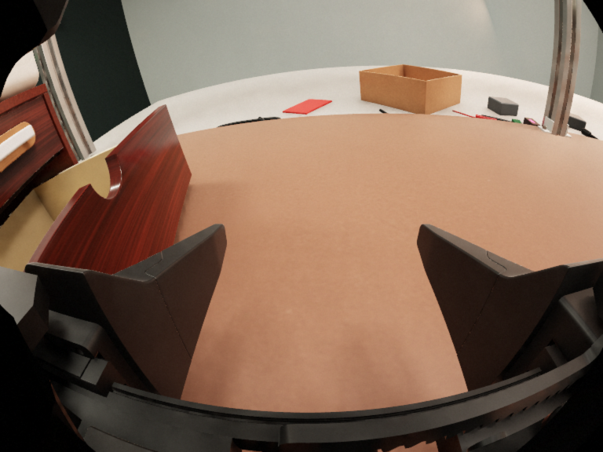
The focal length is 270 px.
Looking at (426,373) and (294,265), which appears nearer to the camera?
(426,373)

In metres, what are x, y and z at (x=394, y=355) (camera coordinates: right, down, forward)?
(0.053, 0.074, 0.134)

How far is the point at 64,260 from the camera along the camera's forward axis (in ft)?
0.277

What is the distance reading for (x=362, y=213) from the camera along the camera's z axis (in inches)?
9.13

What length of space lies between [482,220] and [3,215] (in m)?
0.685

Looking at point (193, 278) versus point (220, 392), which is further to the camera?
point (220, 392)

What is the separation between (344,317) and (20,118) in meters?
0.379

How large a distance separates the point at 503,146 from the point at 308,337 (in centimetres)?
37.6

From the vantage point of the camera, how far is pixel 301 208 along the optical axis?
25.0 centimetres

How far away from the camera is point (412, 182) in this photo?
25.8 cm

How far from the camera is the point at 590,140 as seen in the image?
310mm

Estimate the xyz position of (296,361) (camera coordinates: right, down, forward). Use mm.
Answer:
(-3, 78, 141)

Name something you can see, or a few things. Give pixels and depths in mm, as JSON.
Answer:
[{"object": "carton", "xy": [414, 90], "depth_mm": 424}, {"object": "flat red rectangle", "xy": [299, 109], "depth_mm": 533}, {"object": "adapter", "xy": [508, 105], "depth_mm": 416}]

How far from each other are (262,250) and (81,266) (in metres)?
0.140

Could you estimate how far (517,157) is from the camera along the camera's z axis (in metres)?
0.276

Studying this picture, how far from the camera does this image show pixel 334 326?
0.156m

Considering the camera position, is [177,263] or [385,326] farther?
[385,326]

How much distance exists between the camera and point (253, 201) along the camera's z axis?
0.272 meters
